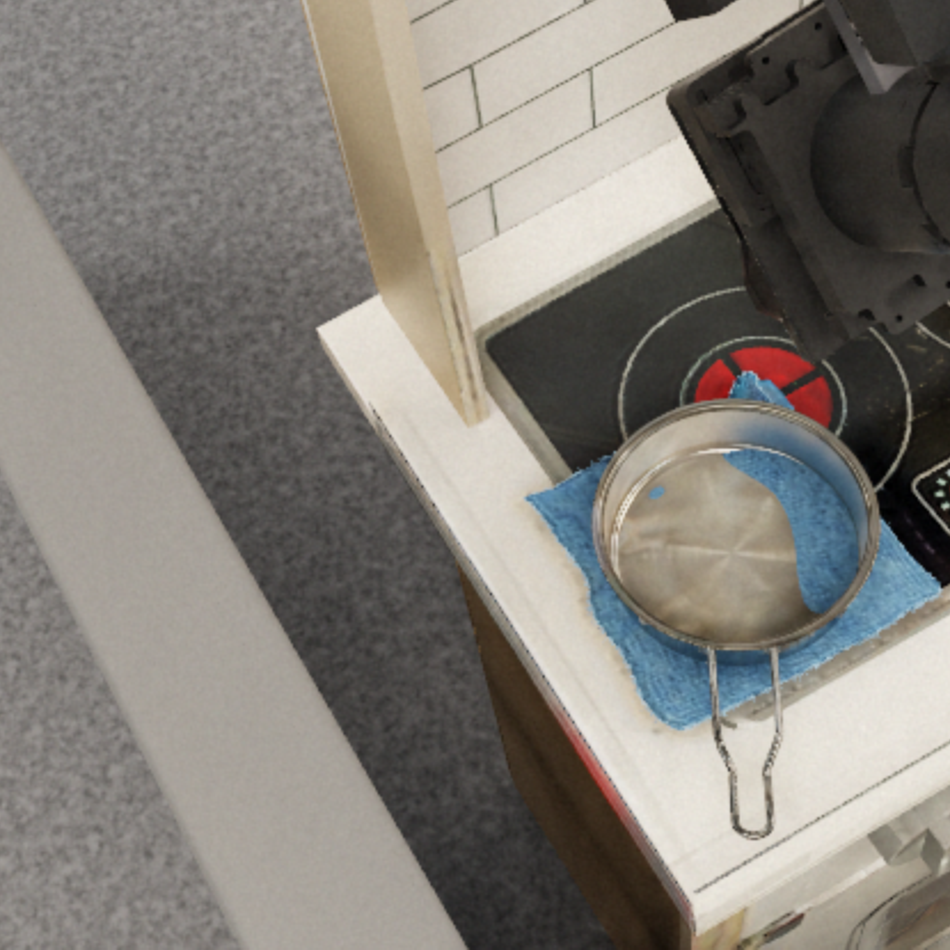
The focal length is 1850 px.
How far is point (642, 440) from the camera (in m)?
0.67
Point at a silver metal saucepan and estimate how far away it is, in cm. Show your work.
Location: (719, 582)
Endpoints: (668, 649), (878, 542)
Span in pixels = √((878 - 668)² + (649 - 542)²) = 236 px
Real span ≈ 8.1 cm
Depth = focal length × real span / span in pixels = 1850 × 8.1 / 236 = 63.5 cm
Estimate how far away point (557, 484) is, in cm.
71.1
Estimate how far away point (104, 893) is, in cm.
133.3
